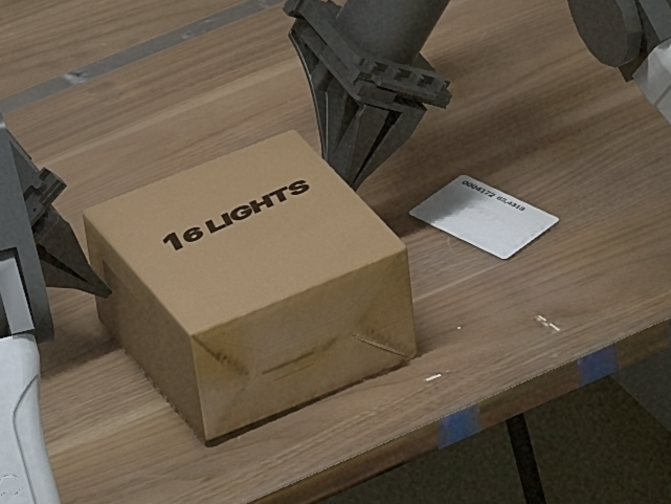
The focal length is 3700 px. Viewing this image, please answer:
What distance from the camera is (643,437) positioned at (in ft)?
11.71

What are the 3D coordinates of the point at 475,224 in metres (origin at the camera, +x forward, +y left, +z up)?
(2.398, -0.091, 0.018)

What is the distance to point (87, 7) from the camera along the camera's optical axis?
104.72 inches

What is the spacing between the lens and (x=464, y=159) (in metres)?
2.46

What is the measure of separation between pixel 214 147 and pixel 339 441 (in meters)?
0.33

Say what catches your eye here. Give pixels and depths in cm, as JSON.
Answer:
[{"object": "white card", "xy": [512, 219], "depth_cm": 239.8}, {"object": "cardboard packing box", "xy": [246, 241], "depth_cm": 225.8}]

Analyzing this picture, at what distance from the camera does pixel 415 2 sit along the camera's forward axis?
7.579 feet

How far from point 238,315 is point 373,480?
1368 millimetres

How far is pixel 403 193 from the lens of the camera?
2.44m

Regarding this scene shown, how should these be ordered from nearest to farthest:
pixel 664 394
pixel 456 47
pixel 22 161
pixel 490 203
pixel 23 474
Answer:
pixel 23 474, pixel 22 161, pixel 490 203, pixel 456 47, pixel 664 394

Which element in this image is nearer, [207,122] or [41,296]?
[41,296]

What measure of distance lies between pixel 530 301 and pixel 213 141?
0.955 ft

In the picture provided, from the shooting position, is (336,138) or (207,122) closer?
(336,138)

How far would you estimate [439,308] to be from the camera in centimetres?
233.3

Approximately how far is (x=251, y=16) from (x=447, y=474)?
1014mm

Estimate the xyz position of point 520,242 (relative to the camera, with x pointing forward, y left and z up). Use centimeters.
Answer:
(237.7, -11.9, 0.6)

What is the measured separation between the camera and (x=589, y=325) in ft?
7.56

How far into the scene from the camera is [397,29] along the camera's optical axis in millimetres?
2317
